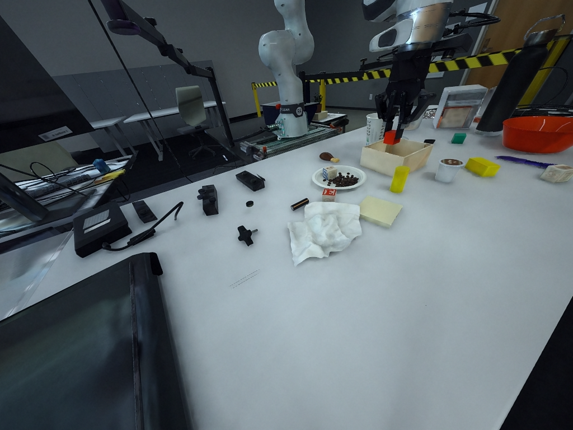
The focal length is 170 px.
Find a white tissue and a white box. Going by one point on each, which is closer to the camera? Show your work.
White tissue: at (313, 229), depth ≈ 35.9 cm
White box: at (465, 104), depth ≈ 67.6 cm
Depths: 35.9 < 67.6
Answer: white tissue
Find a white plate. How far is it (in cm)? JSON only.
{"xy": [353, 171], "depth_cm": 52.8}
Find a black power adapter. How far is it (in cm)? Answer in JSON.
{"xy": [93, 222], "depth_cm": 44.2}
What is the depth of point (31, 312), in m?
0.261
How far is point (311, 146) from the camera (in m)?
0.784
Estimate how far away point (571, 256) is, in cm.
25.8
